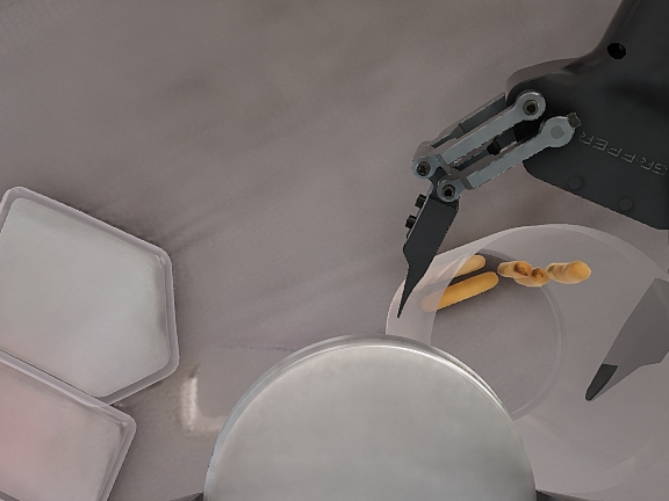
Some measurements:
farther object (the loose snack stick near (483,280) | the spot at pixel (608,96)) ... the loose snack stick near (483,280)
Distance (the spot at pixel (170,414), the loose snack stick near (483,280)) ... 6.8 inches
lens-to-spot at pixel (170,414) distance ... 14.8 inches
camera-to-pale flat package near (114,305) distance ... 14.3 inches
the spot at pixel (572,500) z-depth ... 7.3 inches
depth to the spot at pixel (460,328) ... 14.9 inches
